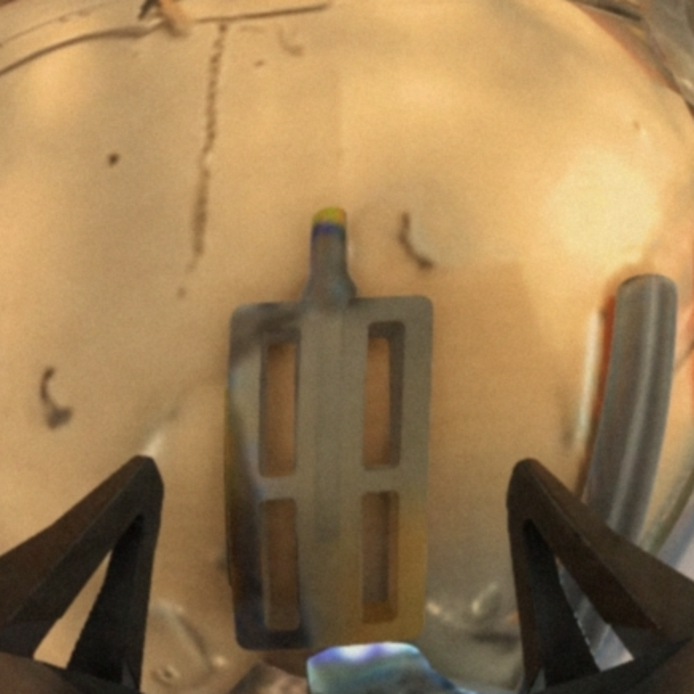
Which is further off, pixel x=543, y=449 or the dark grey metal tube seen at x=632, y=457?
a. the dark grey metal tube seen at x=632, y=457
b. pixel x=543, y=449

b.

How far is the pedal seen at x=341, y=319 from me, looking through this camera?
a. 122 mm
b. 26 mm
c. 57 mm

a.

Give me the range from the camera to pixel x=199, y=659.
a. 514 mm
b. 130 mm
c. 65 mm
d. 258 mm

b.

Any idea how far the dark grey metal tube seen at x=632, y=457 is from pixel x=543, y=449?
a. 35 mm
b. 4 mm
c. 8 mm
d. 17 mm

a.

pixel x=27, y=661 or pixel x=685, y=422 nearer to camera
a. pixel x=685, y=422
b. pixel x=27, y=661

b.

